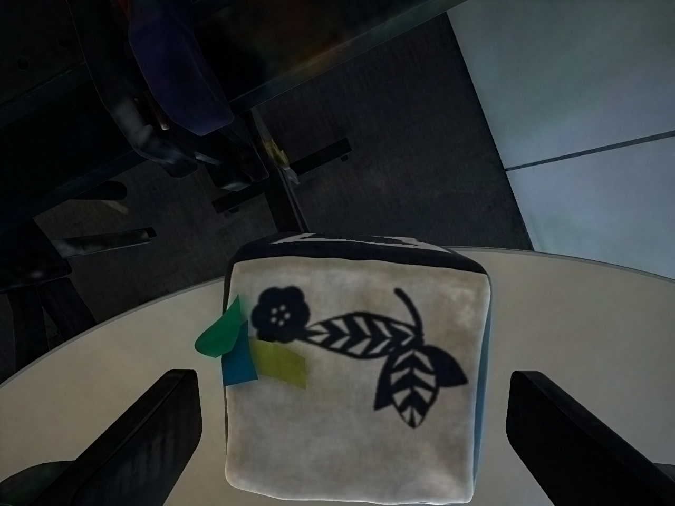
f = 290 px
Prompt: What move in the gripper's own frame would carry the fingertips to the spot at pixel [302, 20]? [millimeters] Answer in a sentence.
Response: From the current fingertip position, the spot at pixel [302, 20] is reached by moving 23 mm to the left, 152 mm up and 92 mm forward.

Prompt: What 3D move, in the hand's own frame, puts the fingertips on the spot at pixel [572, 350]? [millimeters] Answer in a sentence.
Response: Measured from the fingertips in the tool frame, the spot at pixel [572, 350] lies 133 mm to the right, 30 mm down and 71 mm forward.

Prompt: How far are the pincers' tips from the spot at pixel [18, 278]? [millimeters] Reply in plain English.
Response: Straight-line range from the fingertips to the spot at pixel [18, 278]: 278 mm.

